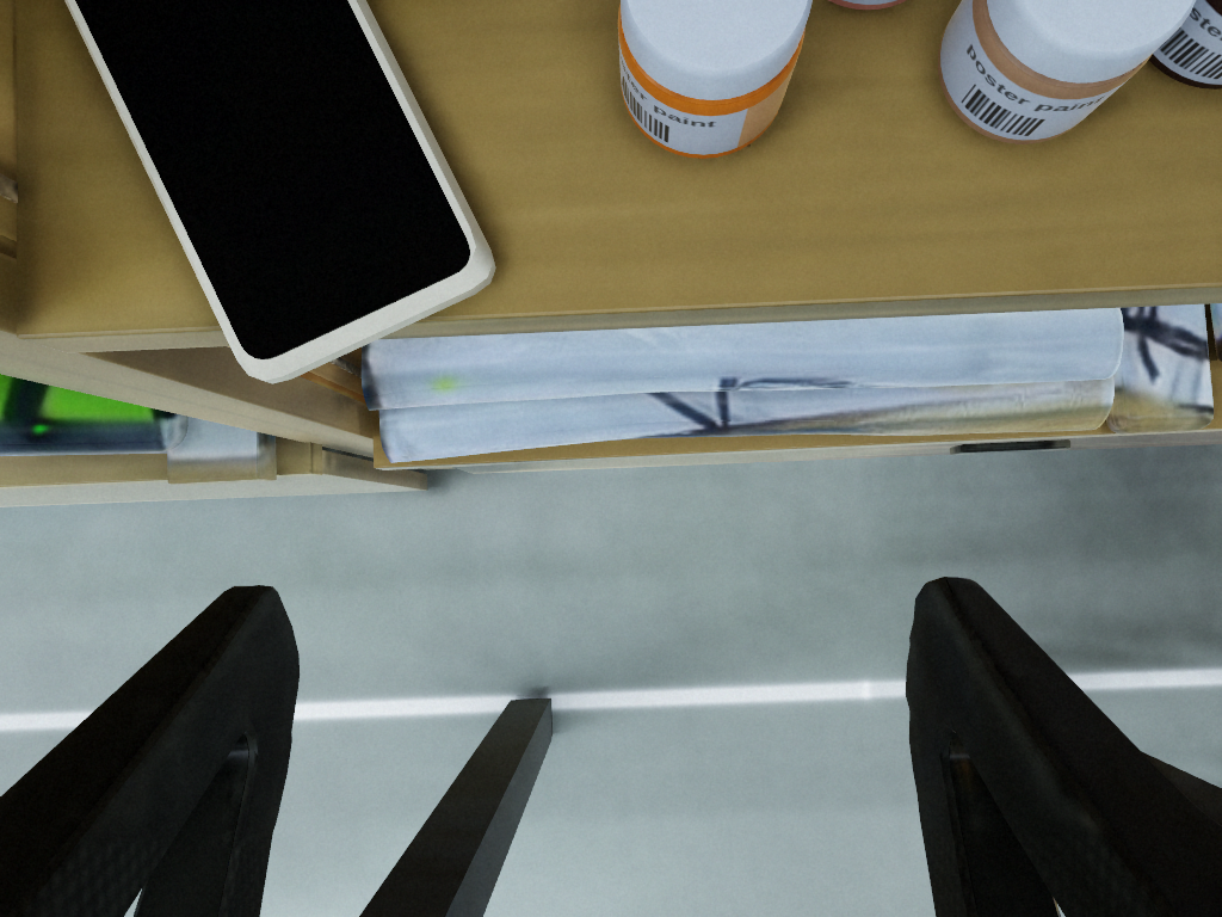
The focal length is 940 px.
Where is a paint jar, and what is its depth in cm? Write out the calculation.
Location: (1017, 96)
Opposite edges: (937, 53), (1098, 105)
Size in the image = sqrt((1098 - 937)**2 + (105 - 53)**2) = 169 px
Real size ~ 4.6 cm
Depth = focal length * real size / size in the image = 940 * 4.6 / 169 = 25.6 cm
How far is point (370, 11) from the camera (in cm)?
27.3
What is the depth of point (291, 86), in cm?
26.7
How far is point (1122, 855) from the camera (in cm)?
6.3
